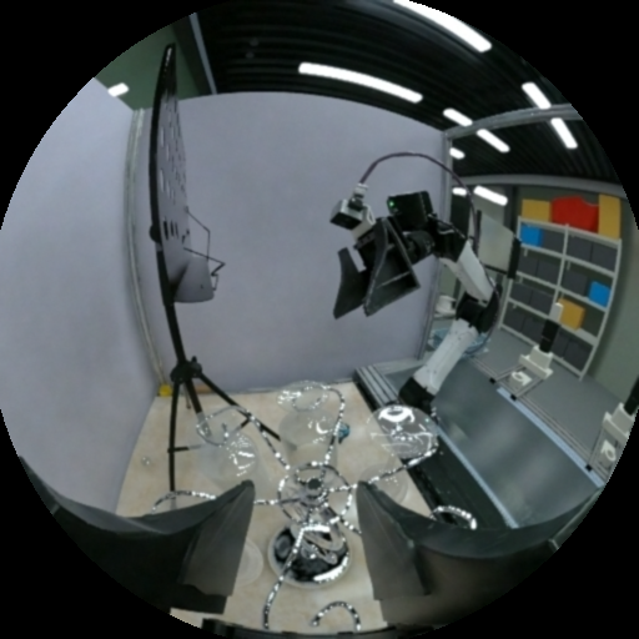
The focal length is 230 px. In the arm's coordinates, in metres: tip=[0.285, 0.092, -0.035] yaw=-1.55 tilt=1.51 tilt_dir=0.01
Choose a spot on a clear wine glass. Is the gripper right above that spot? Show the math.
Clear wine glass: pixel (231, 461)
Going straight down, the gripper lands at: (310, 514)
Gap right in the picture ≈ -0.077 m
Gap up in the picture ≈ 0.054 m
Picture right, in the arm's axes = (cos(yaw), sin(yaw)) = (cos(-1.55), sin(-1.55)) = (0.021, -1.000)
Picture up, in the arm's axes = (-sin(yaw), cos(yaw)) = (1.000, 0.021)
Move = gap right × picture right + gap up × picture up = -0.077 × (0.021, -1.000) + 0.054 × (1.000, 0.021) = (0.052, 0.078) m
New position = tip + move = (0.285, 0.092) + (0.052, 0.078) = (0.337, 0.170) m
Length of the move = √(0.052² + 0.078²) = 0.094 m
Lined up (within 0.02 m)? 0.094 ≥ 0.02, so no
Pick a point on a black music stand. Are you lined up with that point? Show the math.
Black music stand: pixel (190, 292)
Going straight down, the gripper lands at: (310, 514)
Gap right in the picture ≈ -0.116 m
Gap up in the picture ≈ 0.123 m
Picture right, in the arm's axes = (cos(yaw), sin(yaw)) = (cos(-1.55), sin(-1.55)) = (0.021, -1.000)
Picture up, in the arm's axes = (-sin(yaw), cos(yaw)) = (1.000, 0.021)
Move = gap right × picture right + gap up × picture up = -0.116 × (0.021, -1.000) + 0.123 × (1.000, 0.021) = (0.121, 0.119) m
New position = tip + move = (0.285, 0.092) + (0.121, 0.119) = (0.406, 0.211) m
Length of the move = √(0.121² + 0.119²) = 0.170 m
Lined up (within 0.02 m)? 0.170 ≥ 0.02, so no
